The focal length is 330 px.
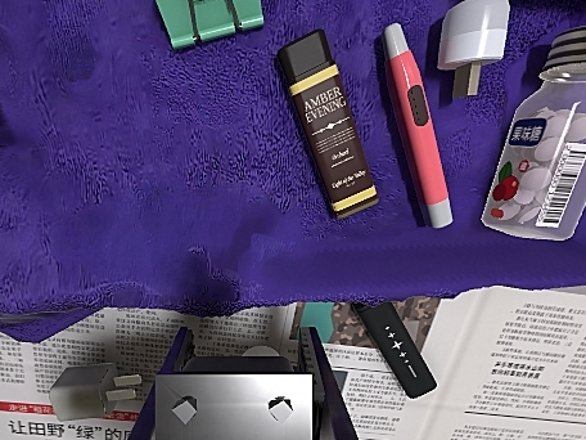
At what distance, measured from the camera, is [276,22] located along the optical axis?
0.159 m

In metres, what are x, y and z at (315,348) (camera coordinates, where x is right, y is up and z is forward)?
(0.008, -0.052, 0.129)

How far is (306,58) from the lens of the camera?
155 mm

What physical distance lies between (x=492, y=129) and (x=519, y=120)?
0.011 metres

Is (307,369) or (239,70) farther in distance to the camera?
(239,70)

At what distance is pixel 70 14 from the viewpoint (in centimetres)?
14.7

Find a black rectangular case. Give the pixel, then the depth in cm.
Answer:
(390, 330), 20.2 cm

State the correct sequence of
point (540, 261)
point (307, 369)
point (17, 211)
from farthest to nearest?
point (540, 261) > point (17, 211) > point (307, 369)

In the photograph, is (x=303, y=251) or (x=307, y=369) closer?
(x=307, y=369)

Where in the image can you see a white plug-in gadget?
(469, 43)

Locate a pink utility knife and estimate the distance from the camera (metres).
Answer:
(405, 75), 0.157 metres

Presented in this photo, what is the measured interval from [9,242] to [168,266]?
0.241ft

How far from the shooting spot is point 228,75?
0.530 feet

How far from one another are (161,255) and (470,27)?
6.37 inches

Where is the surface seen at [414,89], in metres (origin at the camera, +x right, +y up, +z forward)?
(0.050, 0.054, 0.158)

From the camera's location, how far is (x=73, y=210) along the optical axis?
0.157 metres

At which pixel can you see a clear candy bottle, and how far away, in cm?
(566, 166), 16.2 cm

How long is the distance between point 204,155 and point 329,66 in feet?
0.228

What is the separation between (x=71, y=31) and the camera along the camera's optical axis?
0.148 m

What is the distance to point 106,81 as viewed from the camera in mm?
153

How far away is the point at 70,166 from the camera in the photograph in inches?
6.29
